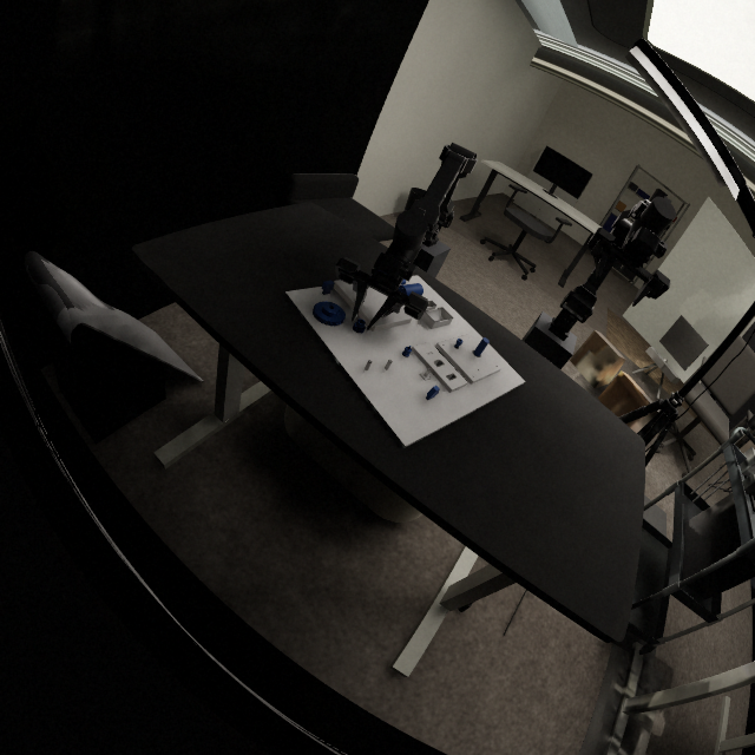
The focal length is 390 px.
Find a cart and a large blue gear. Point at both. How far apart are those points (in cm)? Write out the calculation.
Cart: pixel (655, 564), depth ≈ 146.5 cm
Large blue gear: pixel (321, 310), depth ≈ 72.0 cm
Difference in the image plane ≈ 183.6 cm
Depth difference = 146.5 - 72.0 = 74.5 cm
Distance = √(difference in the image plane² + depth difference²) = √(183.6² + 74.5²) = 198.1 cm
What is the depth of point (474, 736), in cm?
85.0
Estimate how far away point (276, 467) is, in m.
1.33
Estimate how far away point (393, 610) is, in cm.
111.0
